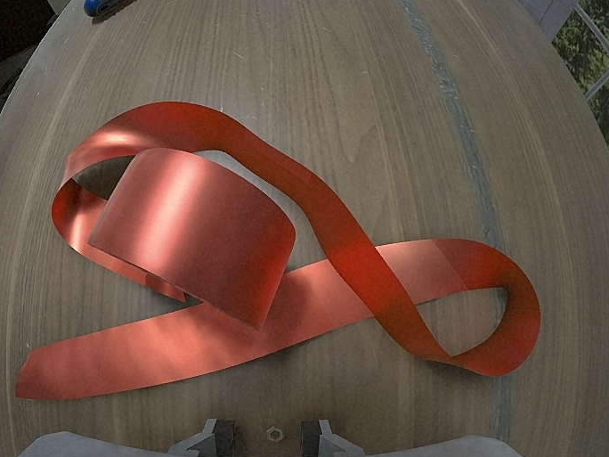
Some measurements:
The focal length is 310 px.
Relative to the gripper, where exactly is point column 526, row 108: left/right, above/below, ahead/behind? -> 257mm right / 243mm up / 63mm forward
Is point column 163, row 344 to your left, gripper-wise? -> Yes
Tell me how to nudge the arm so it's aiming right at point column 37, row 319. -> 166mm left / 49mm up
